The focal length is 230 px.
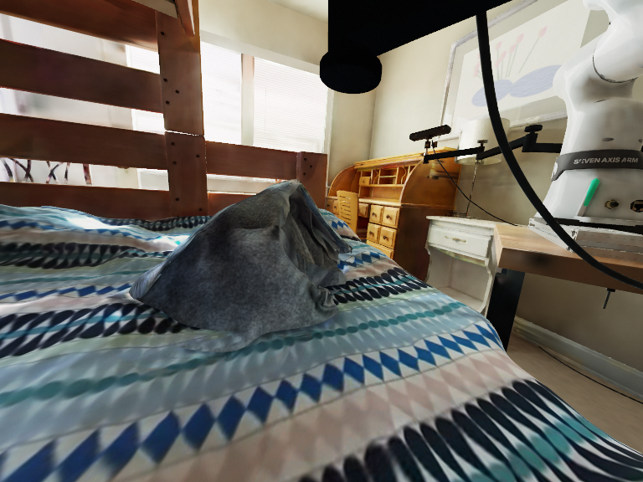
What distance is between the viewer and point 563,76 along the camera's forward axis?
0.516 m

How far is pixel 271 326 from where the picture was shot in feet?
0.991

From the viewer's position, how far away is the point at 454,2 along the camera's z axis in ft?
0.267

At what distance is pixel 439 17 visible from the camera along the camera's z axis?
0.088 metres

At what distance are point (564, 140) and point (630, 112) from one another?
9.0 cm

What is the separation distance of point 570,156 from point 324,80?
2.095 ft

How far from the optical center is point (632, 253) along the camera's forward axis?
0.311 m

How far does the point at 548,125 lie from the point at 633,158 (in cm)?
123.8

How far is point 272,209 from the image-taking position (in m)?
0.380

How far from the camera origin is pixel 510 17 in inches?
56.93

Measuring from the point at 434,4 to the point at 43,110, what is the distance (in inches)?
88.03

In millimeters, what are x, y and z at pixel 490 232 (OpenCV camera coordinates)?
(952, -50, 1277)

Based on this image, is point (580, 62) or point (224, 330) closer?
point (224, 330)

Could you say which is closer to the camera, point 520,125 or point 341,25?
point 341,25

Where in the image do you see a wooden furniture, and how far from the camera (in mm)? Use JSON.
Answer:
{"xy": [415, 159], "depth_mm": 1858}

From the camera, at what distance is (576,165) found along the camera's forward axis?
46.7cm

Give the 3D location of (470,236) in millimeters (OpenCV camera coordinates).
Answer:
(896, -28, 1363)

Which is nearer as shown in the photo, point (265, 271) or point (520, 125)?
point (265, 271)

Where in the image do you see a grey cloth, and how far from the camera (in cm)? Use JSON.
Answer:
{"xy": [275, 238], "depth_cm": 33.7}
